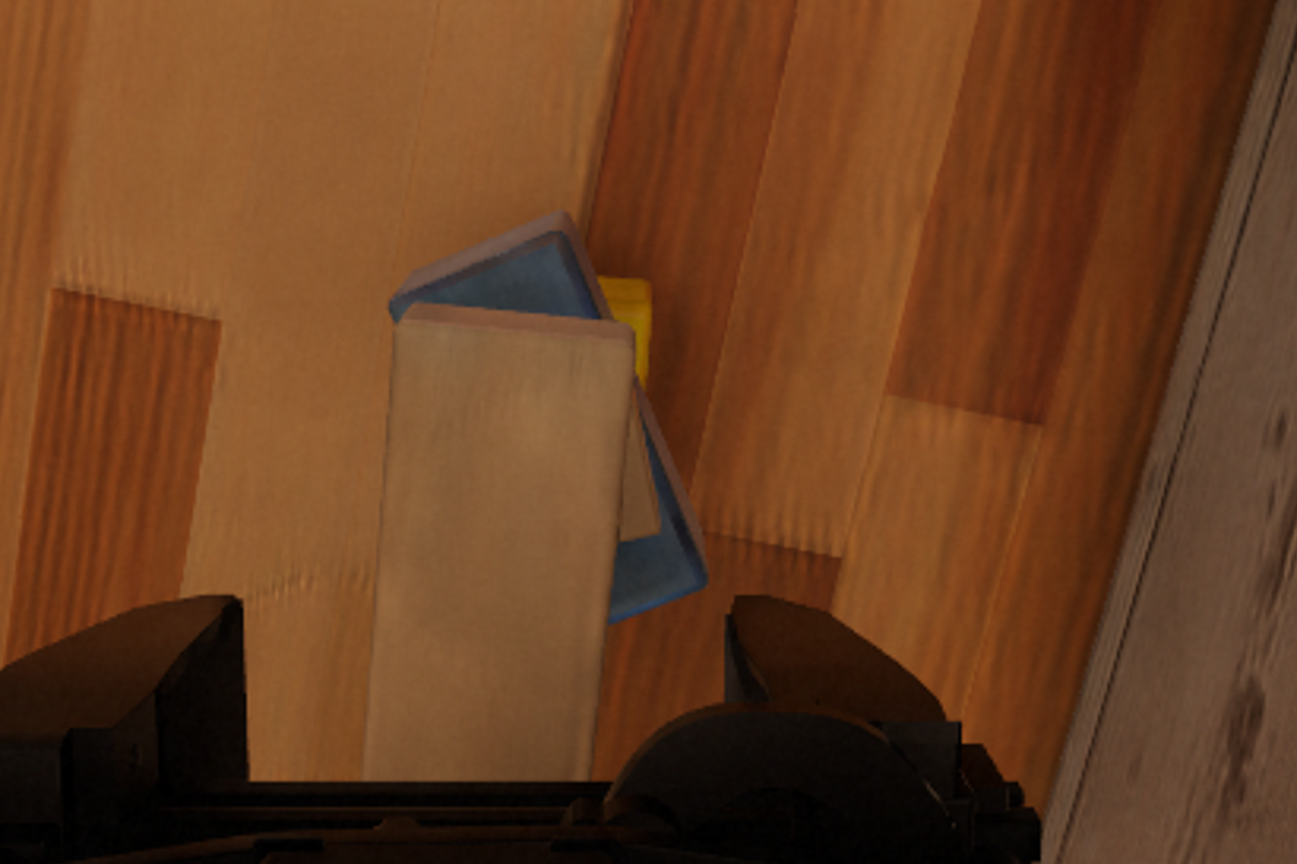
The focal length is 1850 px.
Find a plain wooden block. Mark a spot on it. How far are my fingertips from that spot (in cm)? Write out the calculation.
Where the fingertips would meet: pixel (484, 684), depth ~ 20.3 cm
Plain wooden block: pixel (479, 694), depth ~ 22.9 cm
Ahead = object depth - fingertip depth = 22.9 - 20.3 = 2.6 cm
Right of the fingertips ~ -0.2 cm
Down from the fingertips ~ 0.4 cm
Total distance = sqrt(ahead**2 + right**2 + down**2) = sqrt(2.6**2 + (-0.2)**2 + 0.4**2) = 2.6 cm
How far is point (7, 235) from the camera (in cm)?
33.6
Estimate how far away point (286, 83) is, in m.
0.328
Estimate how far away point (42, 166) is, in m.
0.333
